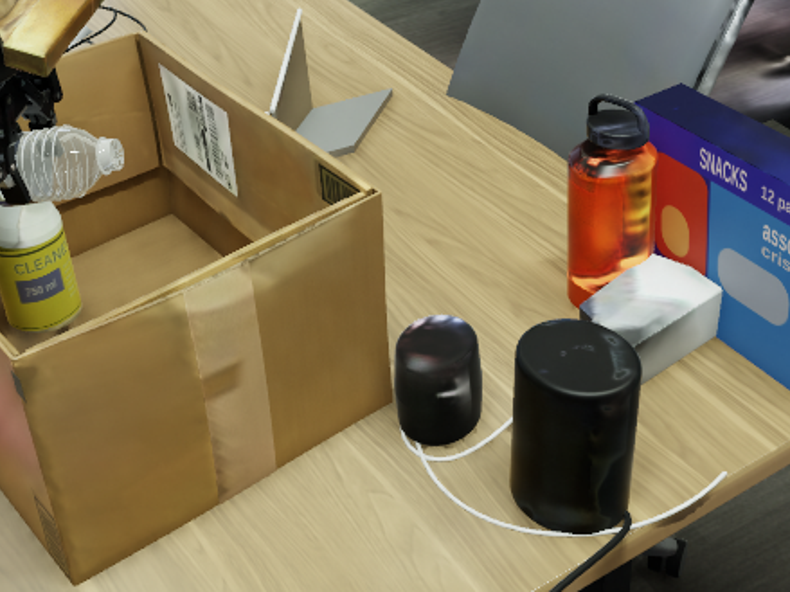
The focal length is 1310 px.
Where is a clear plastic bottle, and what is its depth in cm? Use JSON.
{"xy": [47, 159], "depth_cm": 112.4}
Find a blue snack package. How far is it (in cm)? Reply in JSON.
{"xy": [771, 234], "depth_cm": 130.3}
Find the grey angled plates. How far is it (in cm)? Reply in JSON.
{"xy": [296, 110], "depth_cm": 182.6}
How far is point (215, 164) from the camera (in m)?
1.459
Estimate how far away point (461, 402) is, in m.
1.273
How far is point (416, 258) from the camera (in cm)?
156.6
